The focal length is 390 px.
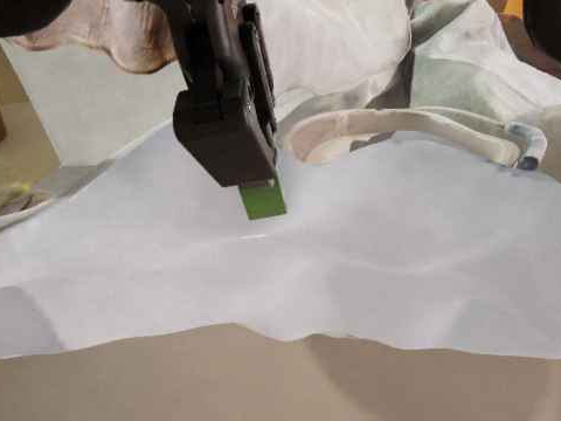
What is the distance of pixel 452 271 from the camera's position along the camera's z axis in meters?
0.326

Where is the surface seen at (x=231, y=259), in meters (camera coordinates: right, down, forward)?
(-0.044, 0.044, 0.349)

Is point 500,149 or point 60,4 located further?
point 500,149

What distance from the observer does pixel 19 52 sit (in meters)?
0.718

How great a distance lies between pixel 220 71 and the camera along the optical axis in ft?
0.476

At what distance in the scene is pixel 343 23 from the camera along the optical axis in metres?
0.704

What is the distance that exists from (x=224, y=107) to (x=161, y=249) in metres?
0.188

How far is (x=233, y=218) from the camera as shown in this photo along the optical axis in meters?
0.256

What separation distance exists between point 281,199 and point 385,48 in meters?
0.684

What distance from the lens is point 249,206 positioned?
0.224 m

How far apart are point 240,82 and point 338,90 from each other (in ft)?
2.008

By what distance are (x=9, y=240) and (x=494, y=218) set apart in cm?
30.0

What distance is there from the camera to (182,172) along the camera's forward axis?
0.791ft

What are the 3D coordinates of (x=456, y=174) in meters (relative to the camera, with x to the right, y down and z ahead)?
(0.106, -0.022, 0.248)

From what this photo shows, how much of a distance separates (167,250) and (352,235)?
5.54 inches

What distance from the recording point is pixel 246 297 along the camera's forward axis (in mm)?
411

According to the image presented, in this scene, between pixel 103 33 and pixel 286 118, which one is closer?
pixel 103 33

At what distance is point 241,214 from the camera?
25.1 centimetres

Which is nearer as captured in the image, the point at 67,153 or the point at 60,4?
the point at 60,4

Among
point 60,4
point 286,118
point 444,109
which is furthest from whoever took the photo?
point 286,118

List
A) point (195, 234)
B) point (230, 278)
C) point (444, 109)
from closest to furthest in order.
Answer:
point (195, 234)
point (230, 278)
point (444, 109)

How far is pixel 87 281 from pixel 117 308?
0.194ft

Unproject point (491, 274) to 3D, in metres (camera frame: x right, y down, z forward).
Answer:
(0.160, 0.049, 0.314)
